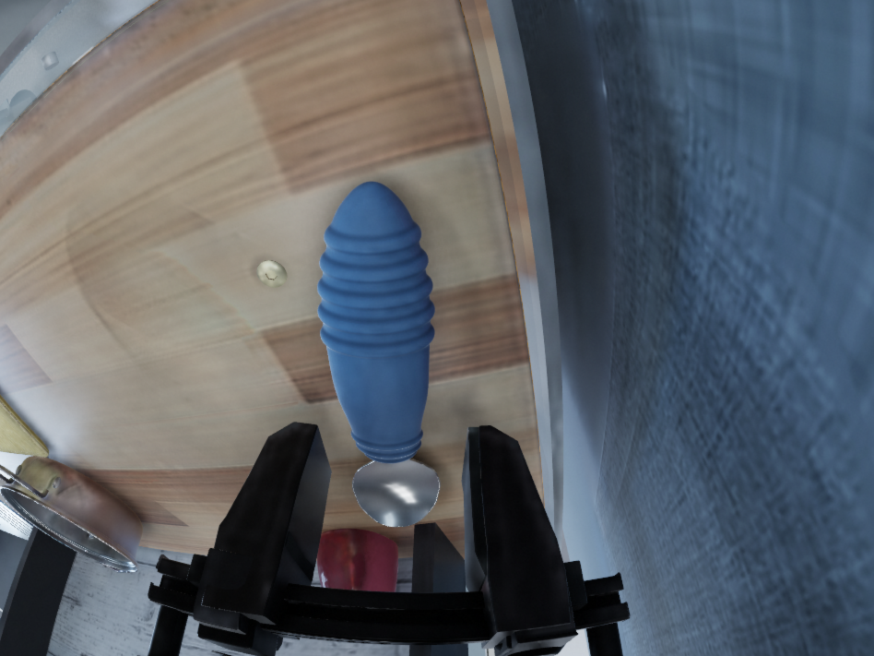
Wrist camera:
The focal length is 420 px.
Q: How much further along its pointing direction must the tool tip go to reach the level of pixel column 407, row 158? Roughly is fine.
A: 0.02 metres
Q: Is the yellow cloth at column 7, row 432 found on the right side of the jaws from the camera's view?
a. Yes b. No
A: b.
Q: how much further forward from fingertips to pixel column 488, row 292
Roughly is fine.
A: 0.02 metres
Q: Which side of the fingers is pixel column 488, row 292 on, and how far over?
a. left 0.02 metres b. right 0.02 metres
A: b.
Q: How far is pixel column 428, row 353 displaced sideways from the gripper fingers? Roughly is fine.
A: right 0.01 metres
Q: Is the gripper's aim off pixel column 407, row 158 by no more than 0.032 metres?
a. Yes b. No
A: b.
